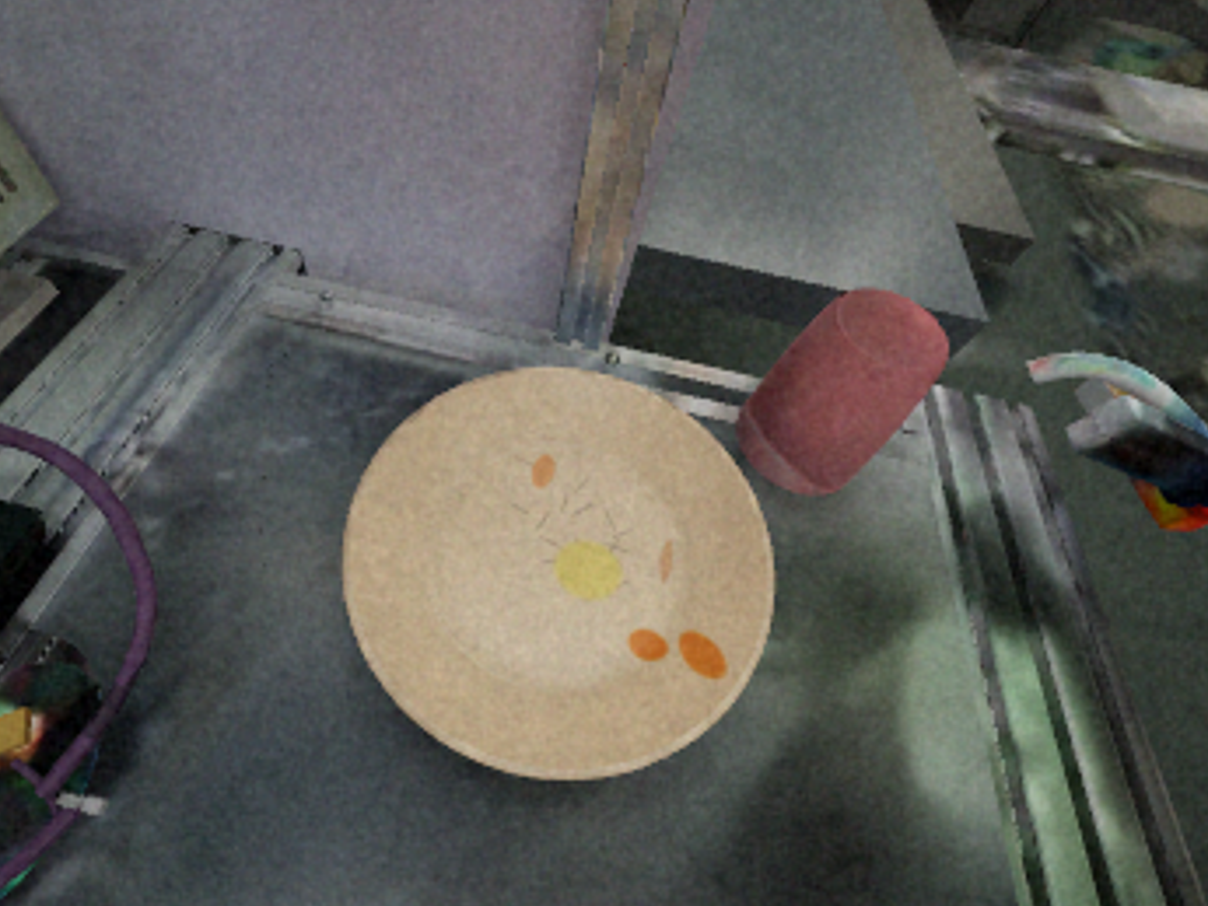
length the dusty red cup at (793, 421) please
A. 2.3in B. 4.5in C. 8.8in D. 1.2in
B
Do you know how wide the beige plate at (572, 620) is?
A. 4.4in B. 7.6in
B
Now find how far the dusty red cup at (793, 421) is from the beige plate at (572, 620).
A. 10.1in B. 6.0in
B
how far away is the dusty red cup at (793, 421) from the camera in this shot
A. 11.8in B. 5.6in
A
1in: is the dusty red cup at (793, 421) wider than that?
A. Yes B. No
A
